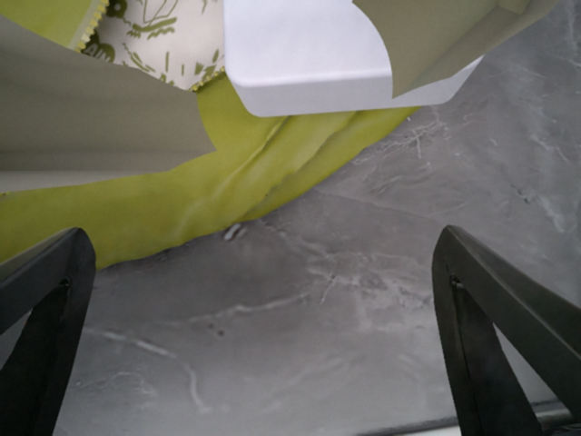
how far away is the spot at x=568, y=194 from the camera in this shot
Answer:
That's 253 millimeters.
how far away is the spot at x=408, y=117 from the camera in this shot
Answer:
That's 273 millimeters.
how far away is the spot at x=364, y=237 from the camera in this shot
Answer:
That's 255 millimeters.
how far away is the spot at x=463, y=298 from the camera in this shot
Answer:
That's 100 millimeters.
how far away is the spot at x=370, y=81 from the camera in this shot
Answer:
That's 129 millimeters.
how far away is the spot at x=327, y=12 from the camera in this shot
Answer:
That's 128 millimeters.
